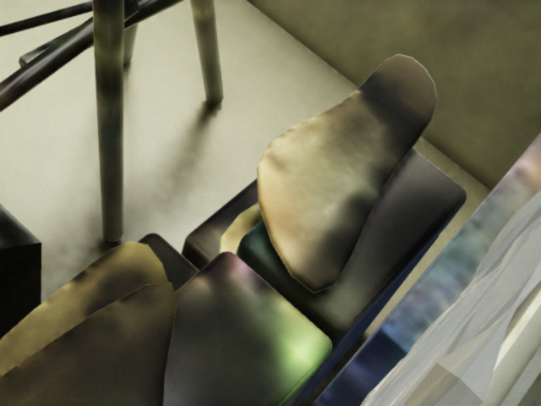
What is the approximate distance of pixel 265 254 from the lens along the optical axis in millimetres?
246

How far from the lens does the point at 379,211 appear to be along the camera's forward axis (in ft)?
0.873

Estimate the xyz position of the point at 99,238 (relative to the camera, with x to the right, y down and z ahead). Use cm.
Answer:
(-7.9, 1.7, 36.4)

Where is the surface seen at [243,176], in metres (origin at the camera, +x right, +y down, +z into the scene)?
(-0.014, -0.014, 0.404)

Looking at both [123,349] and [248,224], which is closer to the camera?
[123,349]

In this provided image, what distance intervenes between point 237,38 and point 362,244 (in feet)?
0.776

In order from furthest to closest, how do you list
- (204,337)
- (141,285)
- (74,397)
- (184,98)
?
1. (184,98)
2. (141,285)
3. (204,337)
4. (74,397)

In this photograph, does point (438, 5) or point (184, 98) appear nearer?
point (438, 5)

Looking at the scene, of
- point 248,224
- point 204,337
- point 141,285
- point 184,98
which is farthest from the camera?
point 184,98

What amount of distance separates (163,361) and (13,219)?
0.305 ft

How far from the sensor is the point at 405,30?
417 millimetres

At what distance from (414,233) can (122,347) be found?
4.27 inches

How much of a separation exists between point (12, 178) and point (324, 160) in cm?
17.8

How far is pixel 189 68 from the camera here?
17.23 inches

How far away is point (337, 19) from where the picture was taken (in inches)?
17.44

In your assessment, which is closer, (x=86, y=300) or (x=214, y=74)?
(x=86, y=300)

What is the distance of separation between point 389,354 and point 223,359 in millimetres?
54

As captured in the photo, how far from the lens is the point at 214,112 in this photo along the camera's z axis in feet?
1.389

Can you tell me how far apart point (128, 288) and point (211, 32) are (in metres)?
0.142

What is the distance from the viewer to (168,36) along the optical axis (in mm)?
447

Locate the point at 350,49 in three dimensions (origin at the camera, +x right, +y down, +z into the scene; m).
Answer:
(0.046, -0.088, 0.449)

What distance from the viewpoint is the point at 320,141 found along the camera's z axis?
26.5cm

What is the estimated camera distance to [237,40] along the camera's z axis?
0.459m
